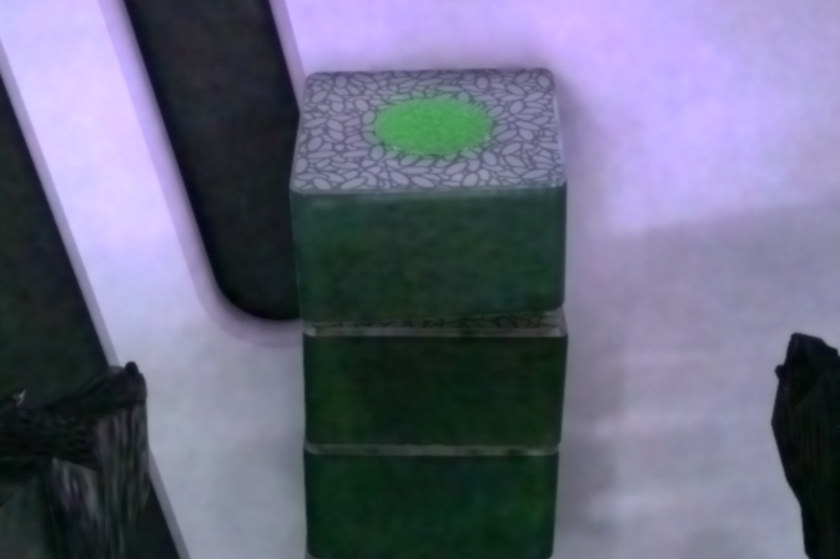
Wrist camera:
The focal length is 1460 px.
[request] What advance is still needed to bring the fingertips level with point [162, 488]?
[reply] about 8.1 cm
[request] Sideways adjustment for point [162, 488]?
[reply] 5.1 cm left
[request] Up or down in the image to point at point [162, 488]?
[reply] down
[request] Measure the sideways offset of point [640, 356] from the jaws.
[reply] 3.3 cm right
[request] What's the approach distance from the fingertips to point [640, 356]?
[reply] about 8.1 cm
